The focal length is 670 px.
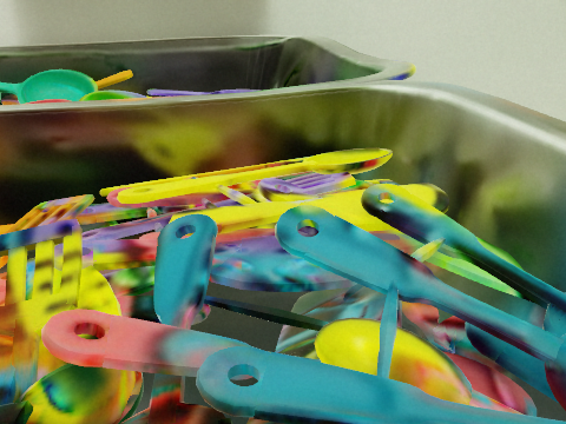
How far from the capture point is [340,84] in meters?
0.247

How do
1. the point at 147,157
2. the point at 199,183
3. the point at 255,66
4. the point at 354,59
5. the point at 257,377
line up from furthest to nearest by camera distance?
the point at 255,66 → the point at 354,59 → the point at 147,157 → the point at 199,183 → the point at 257,377

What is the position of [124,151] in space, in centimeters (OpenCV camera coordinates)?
(-5.4, -2.1, 22.4)

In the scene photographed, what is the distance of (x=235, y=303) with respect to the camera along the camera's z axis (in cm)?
11.3

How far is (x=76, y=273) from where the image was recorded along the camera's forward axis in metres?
0.126

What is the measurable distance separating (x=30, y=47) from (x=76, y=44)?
0.028 meters

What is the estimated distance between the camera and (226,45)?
439 mm

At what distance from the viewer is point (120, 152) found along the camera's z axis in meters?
0.224

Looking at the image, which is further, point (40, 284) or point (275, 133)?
point (275, 133)

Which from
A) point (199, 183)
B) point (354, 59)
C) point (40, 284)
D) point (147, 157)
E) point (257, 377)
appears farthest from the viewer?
point (354, 59)

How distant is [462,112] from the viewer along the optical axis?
8.10 inches

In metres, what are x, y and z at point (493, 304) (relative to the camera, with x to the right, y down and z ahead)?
(0.054, 0.024, 0.172)

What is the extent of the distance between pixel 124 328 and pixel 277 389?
25 mm

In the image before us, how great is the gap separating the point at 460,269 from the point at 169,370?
8.7 centimetres

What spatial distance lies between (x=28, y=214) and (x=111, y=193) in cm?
3.2

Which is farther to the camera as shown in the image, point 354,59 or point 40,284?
point 354,59

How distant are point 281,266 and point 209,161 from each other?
3.96 inches

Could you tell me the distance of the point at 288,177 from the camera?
210 mm

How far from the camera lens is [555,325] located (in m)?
0.118

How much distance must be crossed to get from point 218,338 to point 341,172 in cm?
8.9

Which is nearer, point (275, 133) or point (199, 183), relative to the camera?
point (199, 183)

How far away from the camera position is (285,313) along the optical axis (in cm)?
11.4

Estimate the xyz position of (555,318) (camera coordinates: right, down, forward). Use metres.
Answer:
(0.048, 0.019, 0.119)
